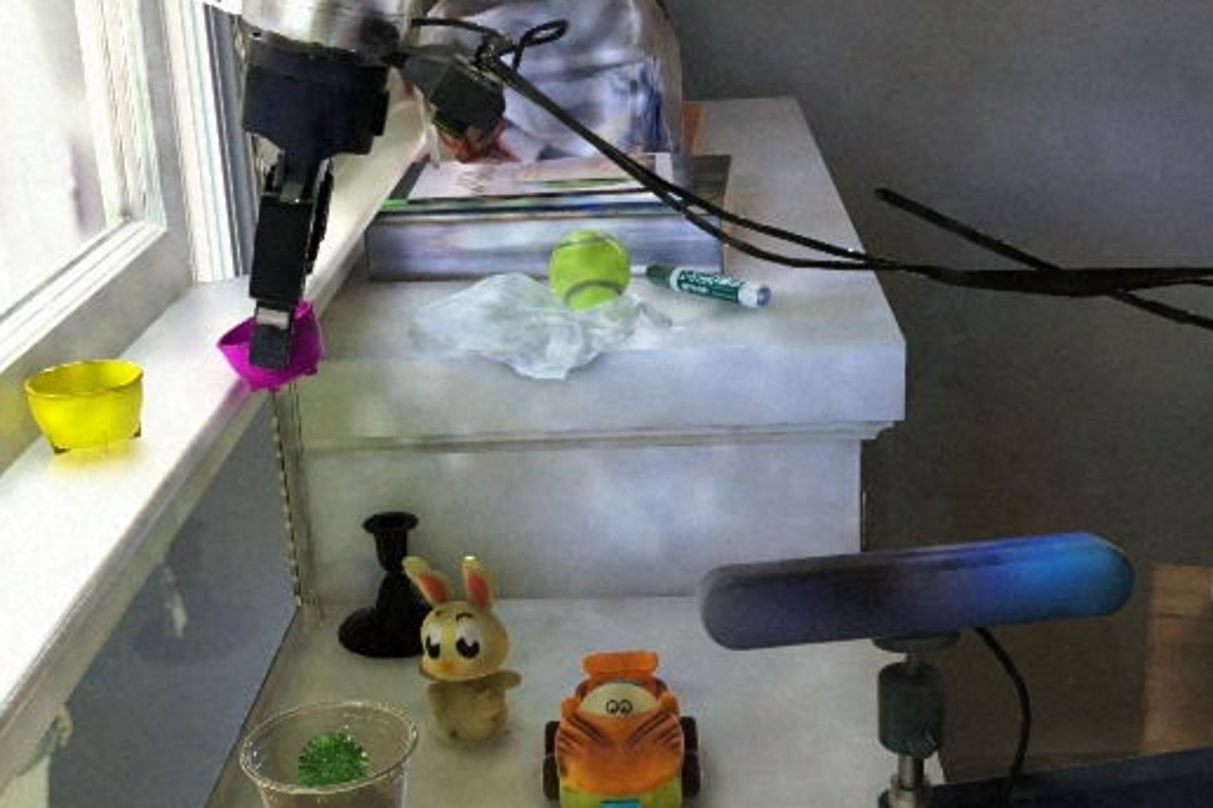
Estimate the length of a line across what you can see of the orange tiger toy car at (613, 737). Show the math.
Real size: about 10.0 cm
Edges: (543, 743), (697, 732)
Apparent size = sqrt((697 - 543)^2 + (743 - 732)^2) = 154 px
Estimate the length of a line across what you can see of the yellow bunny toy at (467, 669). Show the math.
Real size: about 11.4 cm
Edges: (442, 575), (487, 739)
Apparent size = sqrt((487 - 442)^2 + (739 - 575)^2) = 170 px
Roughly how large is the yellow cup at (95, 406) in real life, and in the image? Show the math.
Real size: about 5.4 cm
Edges: (30, 409), (143, 404)
Apparent size = sqrt((143 - 30)^2 + (409 - 404)^2) = 113 px
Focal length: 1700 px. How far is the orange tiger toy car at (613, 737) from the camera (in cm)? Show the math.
Depth = focal length * real size / apparent size = 1700 * 10.0 / 154 = 110.4 cm
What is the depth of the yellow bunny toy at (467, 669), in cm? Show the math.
Depth = focal length * real size / apparent size = 1700 * 11.4 / 170 = 114.0 cm
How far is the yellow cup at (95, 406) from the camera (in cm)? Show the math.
Depth = focal length * real size / apparent size = 1700 * 5.4 / 113 = 81.2 cm
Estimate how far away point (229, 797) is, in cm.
109.5
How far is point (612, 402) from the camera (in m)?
1.252
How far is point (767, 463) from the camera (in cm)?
129.1
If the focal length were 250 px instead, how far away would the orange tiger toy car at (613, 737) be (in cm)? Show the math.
Depth = focal length * real size / apparent size = 250 * 10.0 / 154 = 16.2 cm
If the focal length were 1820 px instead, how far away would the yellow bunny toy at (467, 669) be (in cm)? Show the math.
Depth = focal length * real size / apparent size = 1820 * 11.4 / 170 = 122.0 cm
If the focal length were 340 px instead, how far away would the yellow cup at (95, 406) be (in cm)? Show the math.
Depth = focal length * real size / apparent size = 340 * 5.4 / 113 = 16.2 cm
